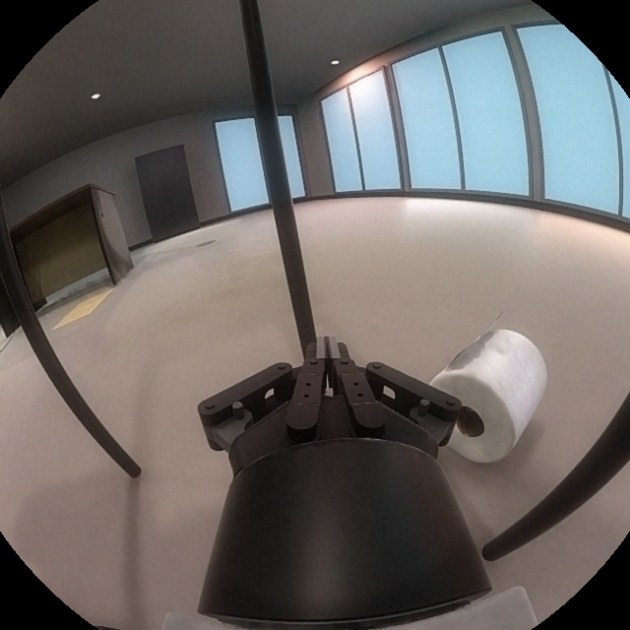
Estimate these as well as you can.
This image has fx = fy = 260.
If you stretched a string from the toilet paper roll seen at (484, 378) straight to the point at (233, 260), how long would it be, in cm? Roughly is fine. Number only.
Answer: 127
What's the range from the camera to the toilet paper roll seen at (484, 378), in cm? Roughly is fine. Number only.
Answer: 19
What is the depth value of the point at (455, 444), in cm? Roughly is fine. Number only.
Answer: 24
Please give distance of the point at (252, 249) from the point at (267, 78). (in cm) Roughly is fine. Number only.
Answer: 131
